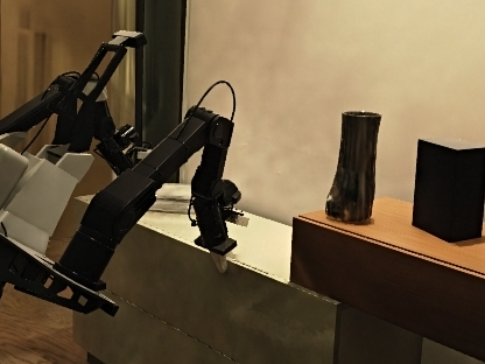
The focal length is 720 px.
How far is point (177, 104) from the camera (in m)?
2.454
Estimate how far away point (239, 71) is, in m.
2.215
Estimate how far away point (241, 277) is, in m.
1.723
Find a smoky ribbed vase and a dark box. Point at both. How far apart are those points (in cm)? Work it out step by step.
Smoky ribbed vase: pixel (357, 186), depth ≈ 155.1 cm
Dark box: pixel (452, 211), depth ≈ 143.4 cm
Gap across the image ≈ 17.4 cm
Depth gap = 155.1 - 143.4 = 11.7 cm
Total distance = sqrt(gap across the image^2 + depth gap^2) = sqrt(17.4^2 + 11.7^2) = 21.0 cm
